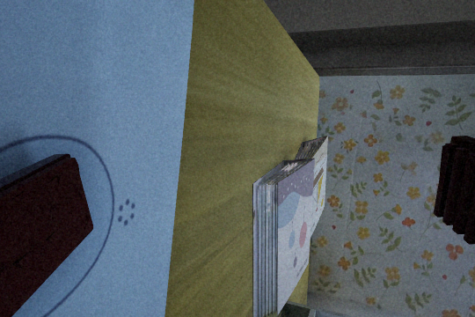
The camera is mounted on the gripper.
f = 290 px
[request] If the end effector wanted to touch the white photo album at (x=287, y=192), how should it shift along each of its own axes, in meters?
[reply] right by 0.038 m, then down by 0.120 m, then forward by 0.246 m
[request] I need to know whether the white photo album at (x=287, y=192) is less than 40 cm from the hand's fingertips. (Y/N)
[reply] Y
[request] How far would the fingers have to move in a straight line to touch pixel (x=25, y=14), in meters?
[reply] 0.076 m
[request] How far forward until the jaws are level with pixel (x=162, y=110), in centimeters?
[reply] 6.1 cm
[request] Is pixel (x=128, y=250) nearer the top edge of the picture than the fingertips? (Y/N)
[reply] N
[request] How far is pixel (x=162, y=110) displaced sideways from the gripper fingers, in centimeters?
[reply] left by 4.3 cm
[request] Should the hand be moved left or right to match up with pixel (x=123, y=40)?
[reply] left
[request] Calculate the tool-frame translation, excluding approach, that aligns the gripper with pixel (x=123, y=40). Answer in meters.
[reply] left by 0.050 m, then up by 0.038 m
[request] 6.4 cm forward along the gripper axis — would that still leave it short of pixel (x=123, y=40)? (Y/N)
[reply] N
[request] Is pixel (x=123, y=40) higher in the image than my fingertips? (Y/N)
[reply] Y
